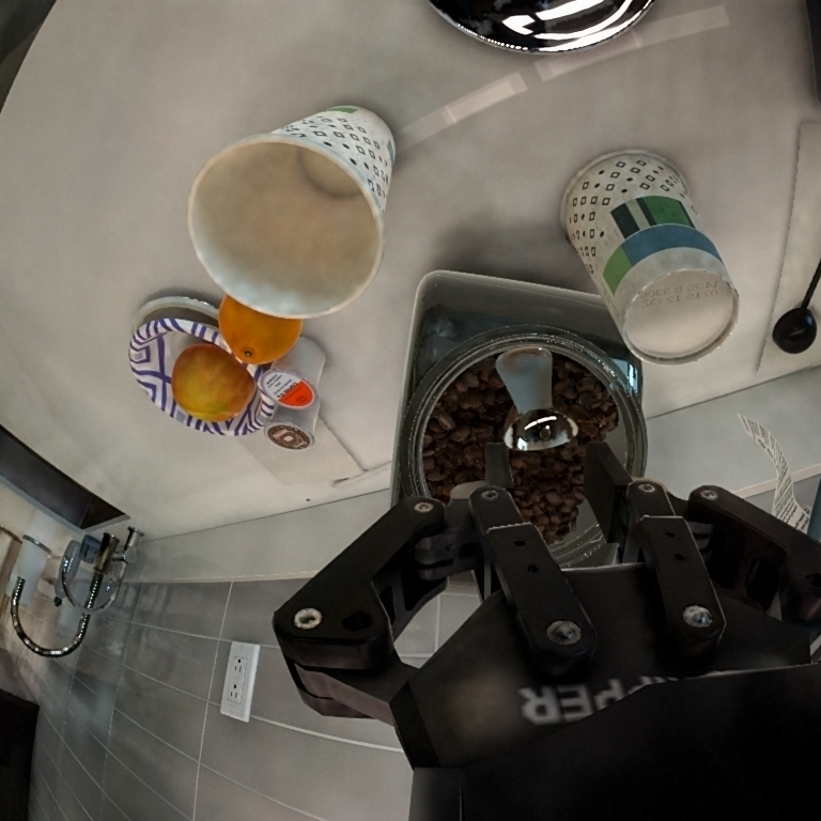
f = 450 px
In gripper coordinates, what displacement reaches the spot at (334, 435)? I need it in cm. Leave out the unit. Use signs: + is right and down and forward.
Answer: [-17.2, 9.5, 27.1]
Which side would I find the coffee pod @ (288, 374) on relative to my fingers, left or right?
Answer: left
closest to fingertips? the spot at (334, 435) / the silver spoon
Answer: silver spoon
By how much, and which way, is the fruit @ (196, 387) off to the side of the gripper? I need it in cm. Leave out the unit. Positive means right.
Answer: -25.3
